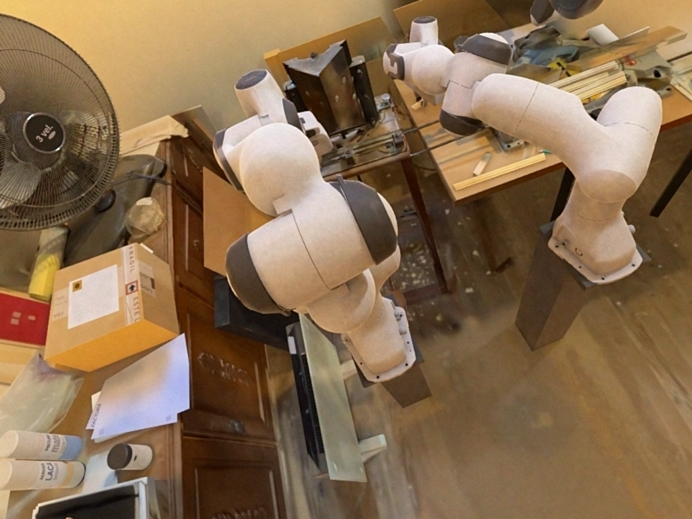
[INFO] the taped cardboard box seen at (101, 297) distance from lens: 4.0 ft
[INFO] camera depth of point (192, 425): 4.1 ft
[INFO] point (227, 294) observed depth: 5.4 ft
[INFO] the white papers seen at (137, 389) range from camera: 4.0 ft
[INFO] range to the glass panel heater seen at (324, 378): 5.0 ft
